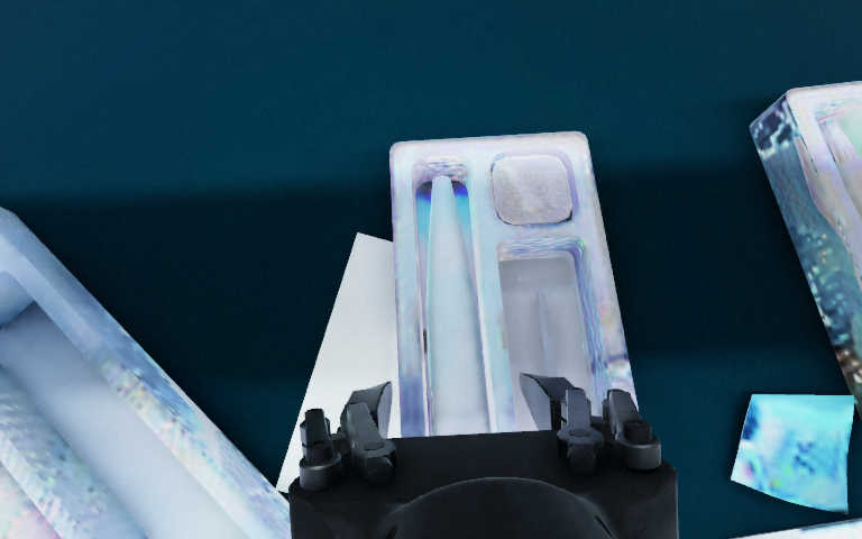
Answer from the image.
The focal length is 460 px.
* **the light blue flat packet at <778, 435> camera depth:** 227 mm
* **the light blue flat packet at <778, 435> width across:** 53 mm
